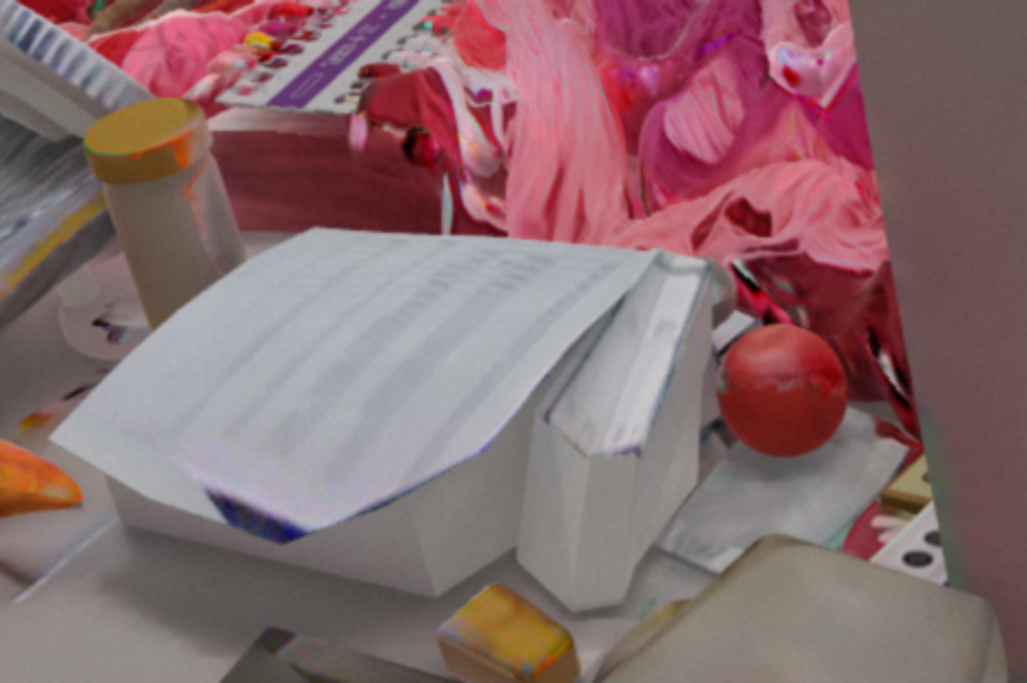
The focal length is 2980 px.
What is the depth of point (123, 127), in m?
1.310
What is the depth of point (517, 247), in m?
1.235
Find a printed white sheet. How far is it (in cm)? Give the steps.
Position in the image: (369, 415)
Endpoints: (127, 487), (568, 243)
Size in pixels = √((568 - 127)² + (487 - 243)²) = 504 px
Actual size ≈ 20.6 cm
Distance = focal length × actual size / size in pixels = 2980 × 20.6 / 504 = 121.8 cm
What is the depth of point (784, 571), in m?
1.047
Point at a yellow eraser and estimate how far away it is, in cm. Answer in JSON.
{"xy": [495, 655], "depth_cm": 107.7}
